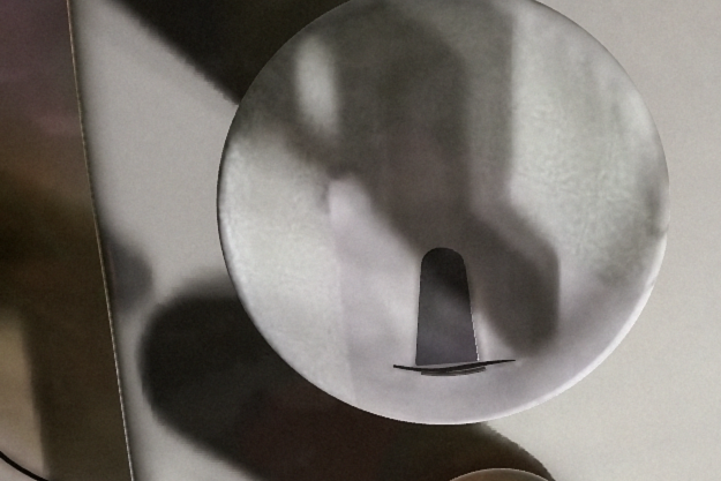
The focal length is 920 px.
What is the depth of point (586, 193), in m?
0.17
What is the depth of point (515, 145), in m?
0.17
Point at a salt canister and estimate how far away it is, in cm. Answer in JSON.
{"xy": [362, 227], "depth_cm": 17.3}
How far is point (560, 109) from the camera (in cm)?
16.4
